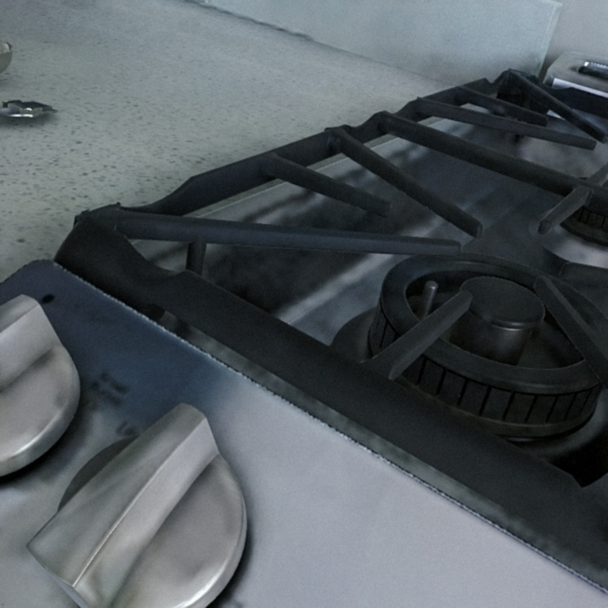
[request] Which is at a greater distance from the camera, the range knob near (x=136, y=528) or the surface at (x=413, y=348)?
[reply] surface at (x=413, y=348)
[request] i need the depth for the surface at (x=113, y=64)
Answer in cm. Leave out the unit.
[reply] 62.9
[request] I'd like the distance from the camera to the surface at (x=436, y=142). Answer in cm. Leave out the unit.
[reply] 44.7
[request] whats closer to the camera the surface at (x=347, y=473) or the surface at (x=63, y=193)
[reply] surface at (x=347, y=473)
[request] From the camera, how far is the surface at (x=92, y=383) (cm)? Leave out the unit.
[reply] 22.9
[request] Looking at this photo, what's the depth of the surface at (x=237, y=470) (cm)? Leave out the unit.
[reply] 20.6
